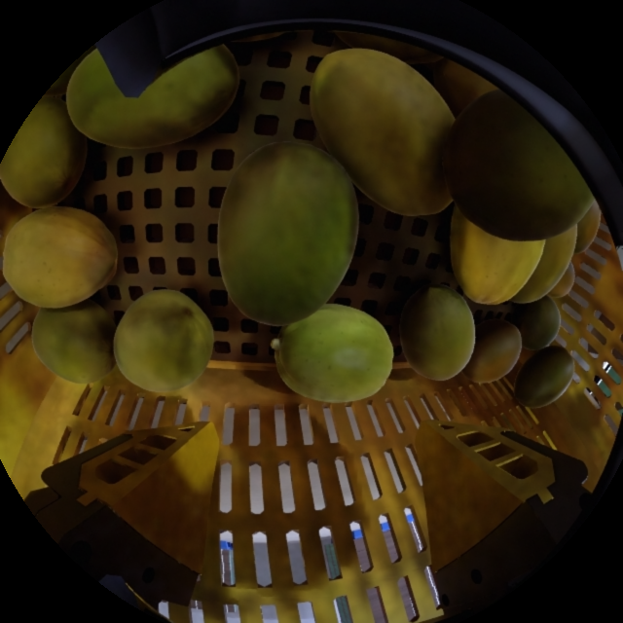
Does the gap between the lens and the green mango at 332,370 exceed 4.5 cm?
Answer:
Yep
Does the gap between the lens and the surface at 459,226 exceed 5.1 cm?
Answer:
Yep
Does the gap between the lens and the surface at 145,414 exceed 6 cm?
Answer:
Yep
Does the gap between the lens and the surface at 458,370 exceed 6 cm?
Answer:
Yep
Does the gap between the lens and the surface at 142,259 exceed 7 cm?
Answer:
Yep
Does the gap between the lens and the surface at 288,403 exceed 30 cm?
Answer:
Nope
